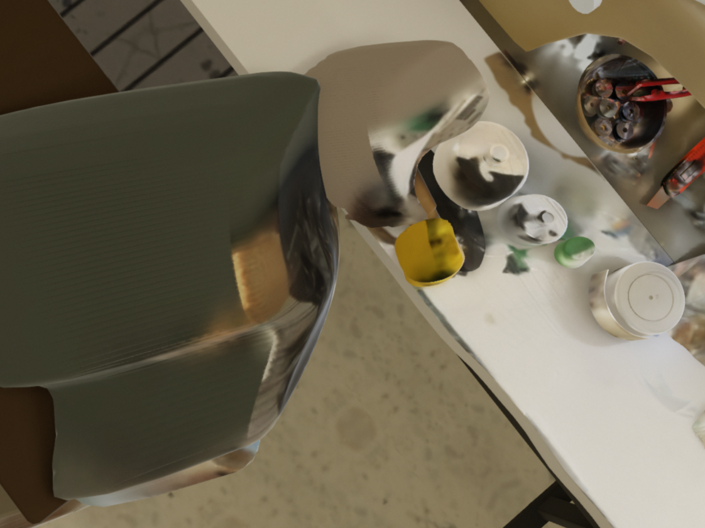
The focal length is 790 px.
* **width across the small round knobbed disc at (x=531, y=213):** 2.8 in.
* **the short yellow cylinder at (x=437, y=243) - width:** 2.4 in.
